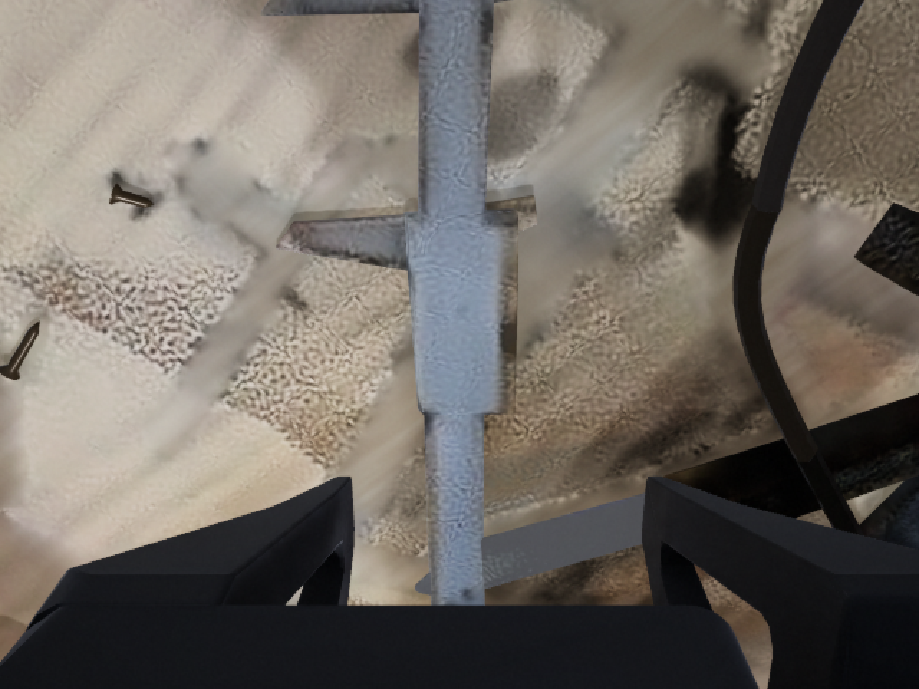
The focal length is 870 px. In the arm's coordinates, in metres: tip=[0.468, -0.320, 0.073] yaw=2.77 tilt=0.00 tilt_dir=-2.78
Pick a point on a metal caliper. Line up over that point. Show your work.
Metal caliper: at (477, 355)
Going straight down, the gripper lands at: (484, 341)
Gap right in the image ~ -0.001 m
Gap up in the image ~ -0.005 m
Image right, in the arm's axes = (cos(yaw), sin(yaw)) = (cos(2.77), sin(2.77)) = (-0.932, 0.363)
Image up, in the arm's axes = (-sin(yaw), cos(yaw)) = (-0.363, -0.932)
Move = gap right * image right + gap up * image up = -0.001 * (-0.932, 0.363) + (-0.005) * (-0.363, -0.932) = (0.003, 0.004) m
Target = tip + move = (0.468, -0.320) + (0.003, 0.004) = (0.471, -0.316) m
Length of the move = sqrt(0.003**2 + 0.004**2) = 0.005 m
Lined up before the move (within 0.02 m)? 0.005 < 0.02, so yes
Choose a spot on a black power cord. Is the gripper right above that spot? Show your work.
Black power cord: at (829, 43)
Going straight down, the gripper lands at: (484, 341)
Gap right in the image ~ 0.074 m
Gap up in the image ~ 0.083 m
Image right, in the arm's axes = (cos(yaw), sin(yaw)) = (cos(2.77), sin(2.77)) = (-0.932, 0.363)
Image up, in the arm's axes = (-sin(yaw), cos(yaw)) = (-0.363, -0.932)
Move = gap right * image right + gap up * image up = 0.074 * (-0.932, 0.363) + 0.083 * (-0.363, -0.932) = (-0.099, -0.050) m
Target = tip + move = (0.468, -0.320) + (-0.099, -0.050) = (0.369, -0.370) m
Length of the move = sqrt((-0.099)**2 + (-0.050)**2) = 0.111 m
Lined up (within 0.02 m)? 0.111 >= 0.02, so no
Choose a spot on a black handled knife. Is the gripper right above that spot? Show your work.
Black handled knife: at (567, 546)
Going straight down, the gripper lands at: (484, 341)
Gap right in the image ~ 0.027 m
Gap up in the image ~ -0.070 m
Image right, in the arm's axes = (cos(yaw), sin(yaw)) = (cos(2.77), sin(2.77)) = (-0.932, 0.363)
Image up, in the arm's axes = (-sin(yaw), cos(yaw)) = (-0.363, -0.932)
Move = gap right * image right + gap up * image up = 0.027 * (-0.932, 0.363) + (-0.070) * (-0.363, -0.932) = (0.000, 0.075) m
Target = tip + move = (0.468, -0.320) + (0.000, 0.075) = (0.468, -0.245) m
Length of the move = sqrt(0.000**2 + 0.075**2) = 0.075 m
Lined up (within 0.02 m)? 0.075 >= 0.02, so no
